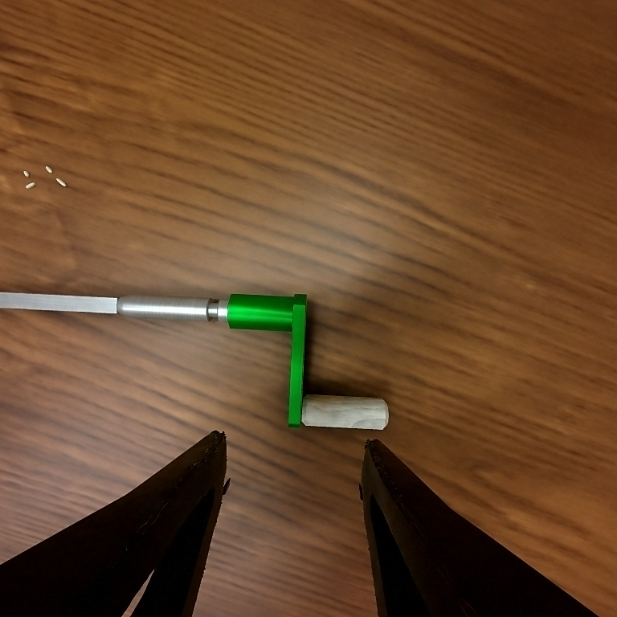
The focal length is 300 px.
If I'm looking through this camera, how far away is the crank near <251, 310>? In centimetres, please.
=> Approximately 14.3 centimetres
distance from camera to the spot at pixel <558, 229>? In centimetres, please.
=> Approximately 16.5 centimetres
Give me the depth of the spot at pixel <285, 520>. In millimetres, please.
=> Approximately 161 millimetres
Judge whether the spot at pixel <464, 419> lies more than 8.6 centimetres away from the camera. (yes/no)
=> Yes
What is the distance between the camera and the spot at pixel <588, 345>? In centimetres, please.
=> Approximately 16.6 centimetres
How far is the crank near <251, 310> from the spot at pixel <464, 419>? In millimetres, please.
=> Approximately 127 millimetres
